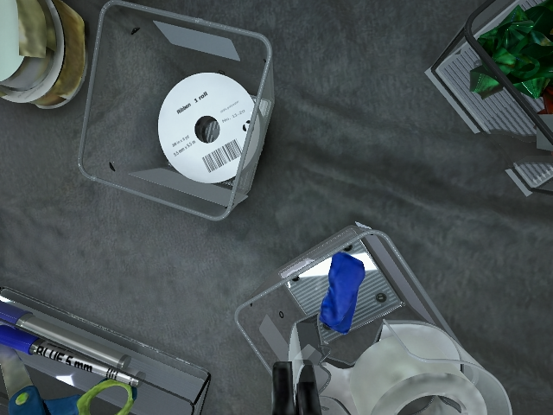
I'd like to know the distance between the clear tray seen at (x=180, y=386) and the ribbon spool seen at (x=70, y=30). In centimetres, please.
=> 32.0
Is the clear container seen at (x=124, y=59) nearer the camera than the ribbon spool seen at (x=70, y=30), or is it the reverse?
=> clear container
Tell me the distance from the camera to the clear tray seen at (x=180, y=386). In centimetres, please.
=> 22.2
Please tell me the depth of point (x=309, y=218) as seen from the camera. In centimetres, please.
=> 21.0
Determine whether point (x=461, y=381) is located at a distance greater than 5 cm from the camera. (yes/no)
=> yes
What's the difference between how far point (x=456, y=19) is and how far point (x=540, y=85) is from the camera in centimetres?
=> 2.6
